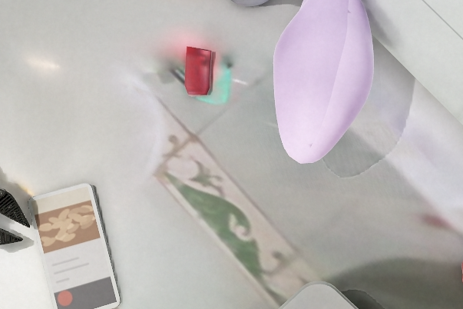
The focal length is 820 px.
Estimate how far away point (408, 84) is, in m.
1.06
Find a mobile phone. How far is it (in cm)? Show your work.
Location: (63, 233)
Edges: (41, 261), (107, 244)
Size in pixels = √((107 - 41)² + (261 - 244)²) = 68 px
True size ≈ 8.5 cm
Depth = focal length · true size / size in pixels = 820 · 8.5 / 68 = 102.5 cm
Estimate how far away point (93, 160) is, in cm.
106.3
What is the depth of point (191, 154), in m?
1.06
